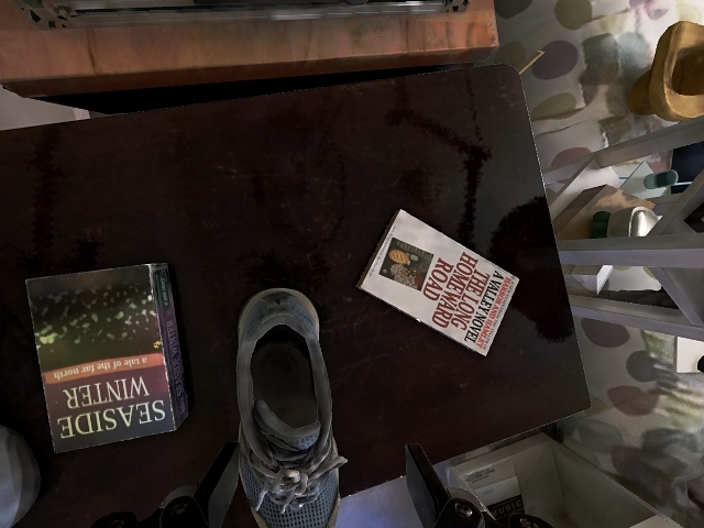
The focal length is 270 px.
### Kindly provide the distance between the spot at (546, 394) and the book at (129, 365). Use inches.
roughly 19.8 inches

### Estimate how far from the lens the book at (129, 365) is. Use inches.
roughly 9.2 inches

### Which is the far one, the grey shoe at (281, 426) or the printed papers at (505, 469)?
the printed papers

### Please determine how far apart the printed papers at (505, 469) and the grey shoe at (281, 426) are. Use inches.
roughly 54.1 inches

